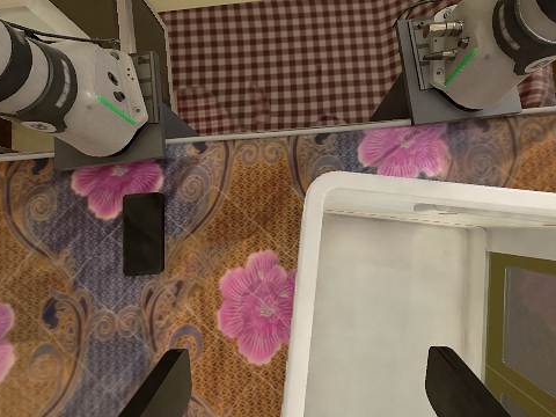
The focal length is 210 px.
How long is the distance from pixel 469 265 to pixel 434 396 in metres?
0.465

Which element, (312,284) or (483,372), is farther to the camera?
(483,372)

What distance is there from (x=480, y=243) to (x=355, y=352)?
12.68 inches

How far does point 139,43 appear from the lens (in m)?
0.879

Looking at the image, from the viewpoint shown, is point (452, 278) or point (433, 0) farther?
point (433, 0)

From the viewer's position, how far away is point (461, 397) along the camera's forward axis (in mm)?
56

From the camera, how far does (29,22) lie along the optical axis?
57.3cm

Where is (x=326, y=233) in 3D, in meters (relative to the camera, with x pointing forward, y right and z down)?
(0.435, 0.109, 0.051)

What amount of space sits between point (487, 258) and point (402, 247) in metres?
0.142

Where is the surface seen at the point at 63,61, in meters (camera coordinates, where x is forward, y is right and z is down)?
(0.355, -0.310, -0.218)

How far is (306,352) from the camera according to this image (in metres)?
0.154

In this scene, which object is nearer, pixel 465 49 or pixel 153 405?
pixel 153 405

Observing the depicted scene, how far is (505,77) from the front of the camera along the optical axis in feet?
1.045

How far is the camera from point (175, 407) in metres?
0.072

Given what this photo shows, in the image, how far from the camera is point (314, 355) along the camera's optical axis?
0.420 m

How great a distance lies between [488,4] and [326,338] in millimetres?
653

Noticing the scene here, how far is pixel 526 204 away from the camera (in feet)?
0.468
